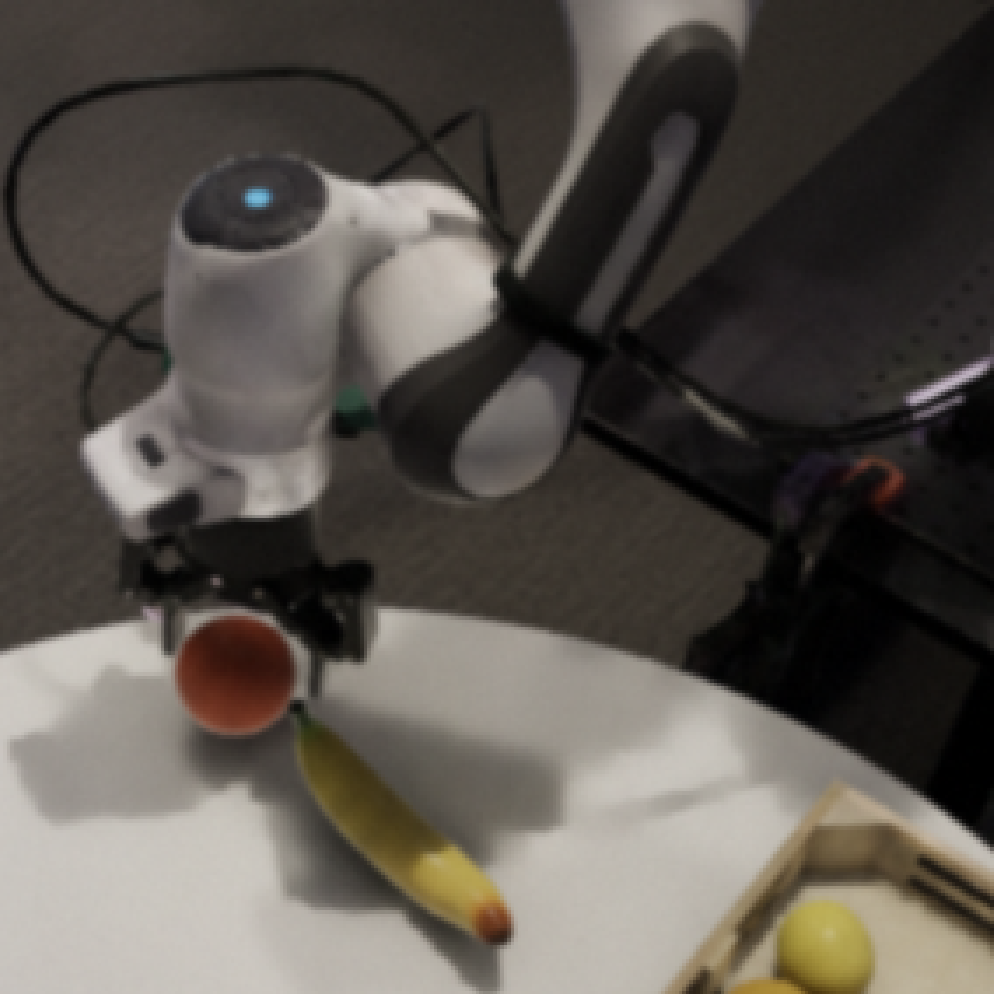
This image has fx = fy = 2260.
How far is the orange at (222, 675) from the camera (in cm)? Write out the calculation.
Physical size ≈ 7.0 cm
Opposite edges: (175, 675), (296, 675)
Apparent size = 296 - 175 = 121 px
Depth = focal length · physical size / apparent size = 2260 · 7.0 / 121 = 130.7 cm
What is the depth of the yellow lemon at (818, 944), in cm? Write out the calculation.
Physical size ≈ 5.9 cm
Opposite edges: (788, 914), (864, 990)
Apparent size = √((864 - 788)² + (990 - 914)²) = 107 px
Depth = focal length · physical size / apparent size = 2260 · 5.9 / 107 = 124.6 cm
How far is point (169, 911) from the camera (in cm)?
128.0
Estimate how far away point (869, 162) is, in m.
1.716
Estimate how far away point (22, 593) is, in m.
2.397
